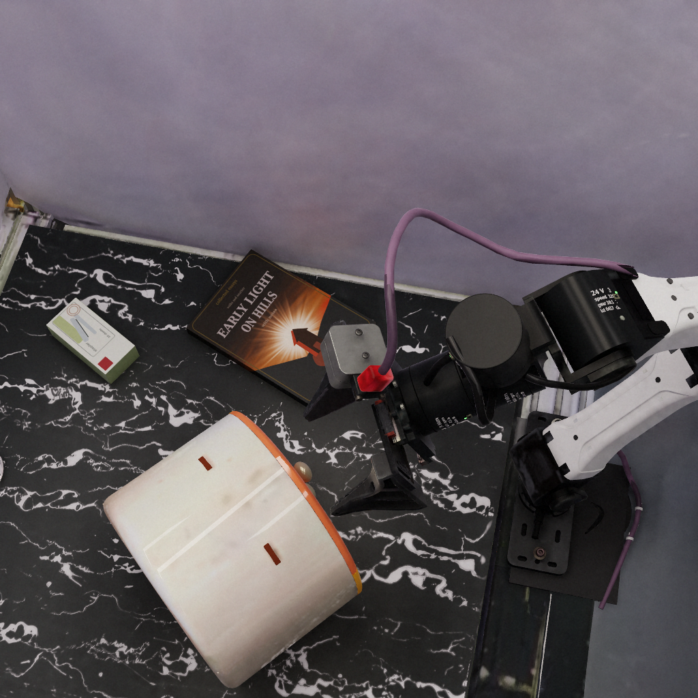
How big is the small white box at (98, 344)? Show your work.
Physical size ≈ 11.6 cm
Edge pixels: (59, 312), (126, 368)
Apparent size = √((126 - 59)² + (368 - 312)²) = 87 px
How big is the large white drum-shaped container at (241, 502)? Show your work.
Physical size ≈ 22.9 cm
Edge pixels: (177, 449), (305, 634)
Apparent size = √((305 - 177)² + (634 - 449)²) = 225 px
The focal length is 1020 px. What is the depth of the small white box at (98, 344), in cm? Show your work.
Depth = focal length × physical size / apparent size = 1020 × 11.6 / 87 = 136.0 cm
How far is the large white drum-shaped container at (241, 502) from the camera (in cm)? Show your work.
Depth = focal length × physical size / apparent size = 1020 × 22.9 / 225 = 103.8 cm
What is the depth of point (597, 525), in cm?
123.8
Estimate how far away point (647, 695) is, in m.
1.155
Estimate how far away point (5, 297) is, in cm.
138.7
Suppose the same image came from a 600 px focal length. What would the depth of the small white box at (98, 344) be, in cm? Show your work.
Depth = focal length × physical size / apparent size = 600 × 11.6 / 87 = 80.0 cm
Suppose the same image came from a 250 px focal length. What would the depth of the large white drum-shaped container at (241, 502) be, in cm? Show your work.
Depth = focal length × physical size / apparent size = 250 × 22.9 / 225 = 25.4 cm
